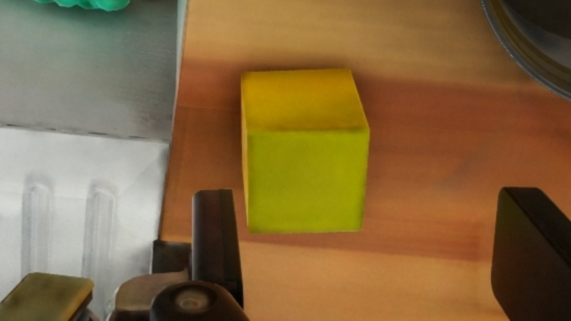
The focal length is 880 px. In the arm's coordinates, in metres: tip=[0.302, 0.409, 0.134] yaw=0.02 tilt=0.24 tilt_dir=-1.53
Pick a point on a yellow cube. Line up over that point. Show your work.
Yellow cube: pixel (314, 164)
Where the gripper would land: (315, 45)
Error right in the image ≈ -0.003 m
Error up in the image ≈ -0.017 m
Image right, in the arm's axes = (cos(yaw), sin(yaw)) = (cos(0.02), sin(0.02)) = (1.000, 0.020)
Image up, in the arm's axes = (-sin(yaw), cos(yaw)) = (-0.020, 1.000)
Move = error right * image right + error up * image up = -0.003 * (1.000, 0.020) + (-0.017) * (-0.020, 1.000) = (-0.003, -0.017) m
New position = tip + move = (0.302, 0.409) + (-0.003, -0.017) = (0.299, 0.392) m
Length of the move = sqrt((-0.003)^2 + (-0.017)^2) = 0.017 m
Already lined up (within 0.02 m)? 0.017 < 0.02, so yes
